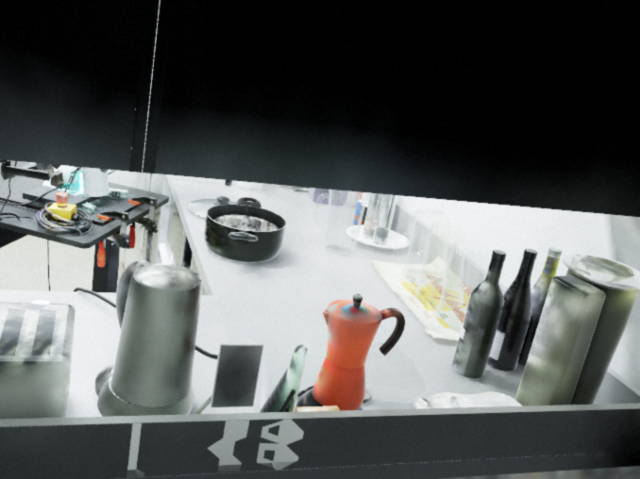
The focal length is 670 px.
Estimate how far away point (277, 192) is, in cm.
274.5
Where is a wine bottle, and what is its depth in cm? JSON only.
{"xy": [469, 356], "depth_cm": 151.6}
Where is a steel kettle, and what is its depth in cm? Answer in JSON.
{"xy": [173, 296], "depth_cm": 111.2}
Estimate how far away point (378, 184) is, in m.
1.000
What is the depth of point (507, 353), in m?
1.577
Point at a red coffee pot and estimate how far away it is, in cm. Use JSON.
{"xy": [351, 356], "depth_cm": 123.0}
